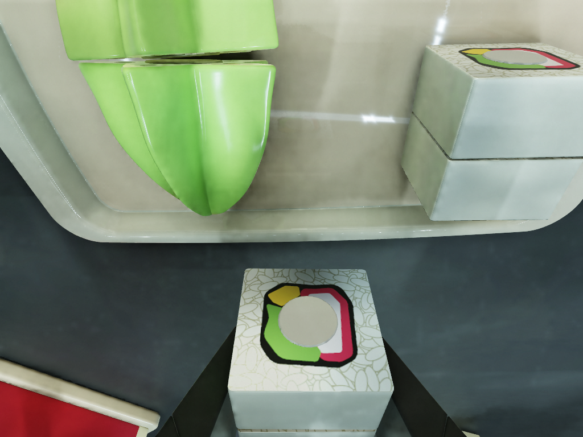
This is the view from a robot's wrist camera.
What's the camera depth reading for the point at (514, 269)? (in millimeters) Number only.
177
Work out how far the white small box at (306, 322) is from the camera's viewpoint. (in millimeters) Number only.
88
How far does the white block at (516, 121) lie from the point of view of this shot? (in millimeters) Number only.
85
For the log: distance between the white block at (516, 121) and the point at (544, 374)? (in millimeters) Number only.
249
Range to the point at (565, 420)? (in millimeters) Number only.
296
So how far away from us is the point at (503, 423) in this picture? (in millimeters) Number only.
301
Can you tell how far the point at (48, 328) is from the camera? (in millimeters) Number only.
209
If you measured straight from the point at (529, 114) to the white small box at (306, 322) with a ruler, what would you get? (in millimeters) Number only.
77
